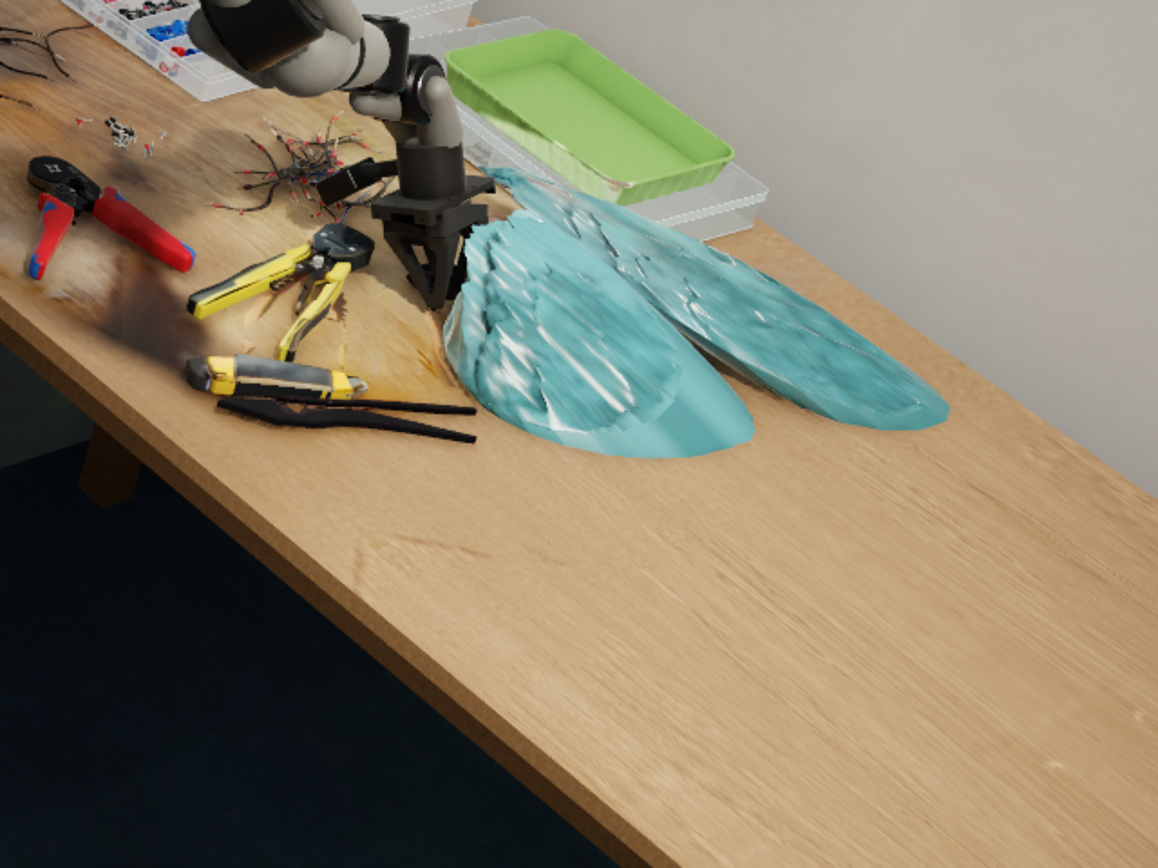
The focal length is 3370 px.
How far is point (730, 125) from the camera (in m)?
3.264
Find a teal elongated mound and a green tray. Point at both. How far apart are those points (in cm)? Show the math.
Teal elongated mound: at (717, 292), depth ≈ 295.0 cm
Green tray: at (541, 96), depth ≈ 320.0 cm
Offset in the image plane ≈ 25.1 cm
Depth offset = 320.0 - 295.0 = 25.0 cm
Distance = √(offset in the image plane² + depth offset²) = √(25.1² + 25.0²) = 35.4 cm
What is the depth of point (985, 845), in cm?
250.6
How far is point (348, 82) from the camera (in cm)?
259.6
